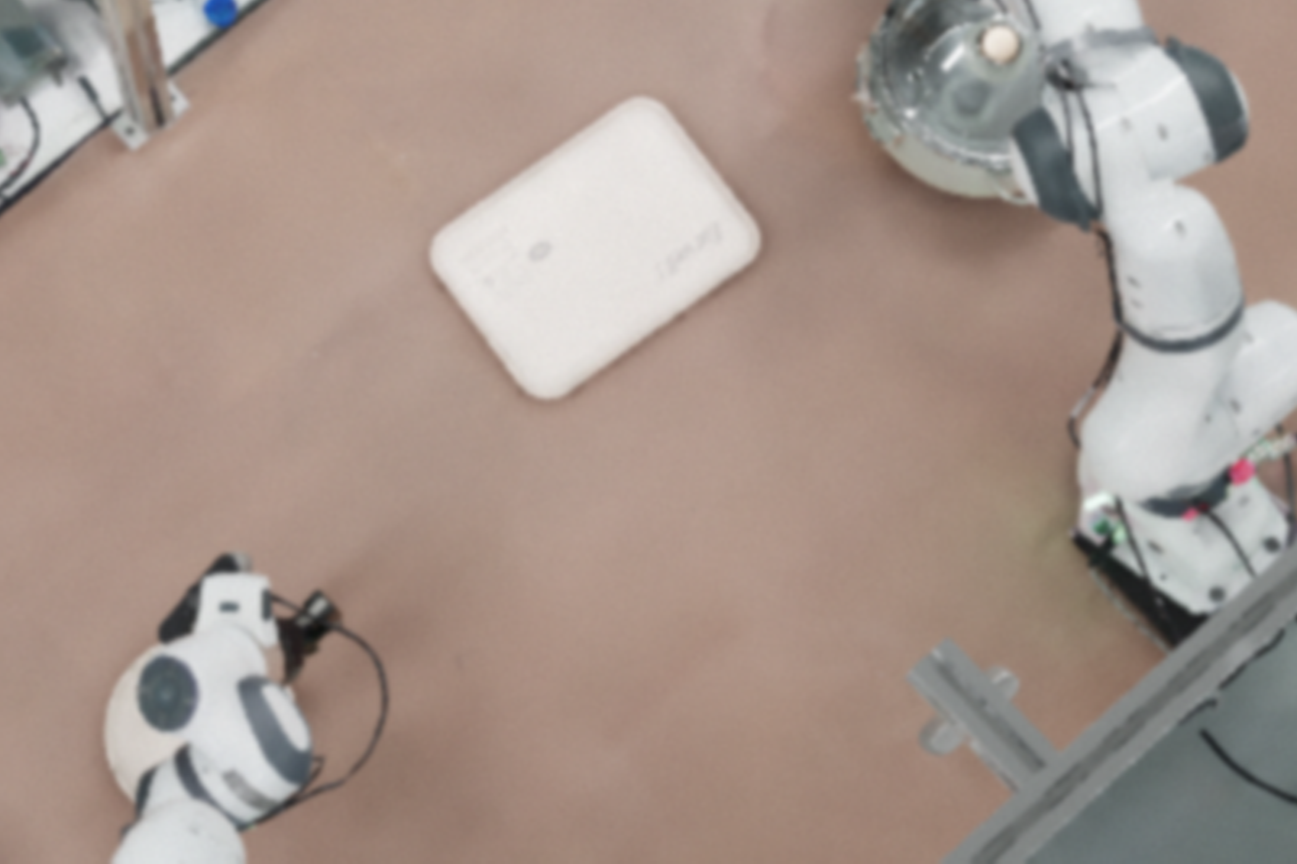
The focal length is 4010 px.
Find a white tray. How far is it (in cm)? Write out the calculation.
Pixel: (532, 260)
Endpoints: (479, 329), (708, 165)
Size in the image = sqrt((708 - 479)^2 + (329 - 165)^2) = 282 px
True size ≈ 30.6 cm
Depth = focal length * true size / size in the image = 4010 * 30.6 / 282 = 435.1 cm
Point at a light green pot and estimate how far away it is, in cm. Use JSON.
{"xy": [907, 153], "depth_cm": 423.7}
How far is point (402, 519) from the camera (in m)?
4.198
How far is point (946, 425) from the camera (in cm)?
421.3
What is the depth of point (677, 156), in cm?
431.9
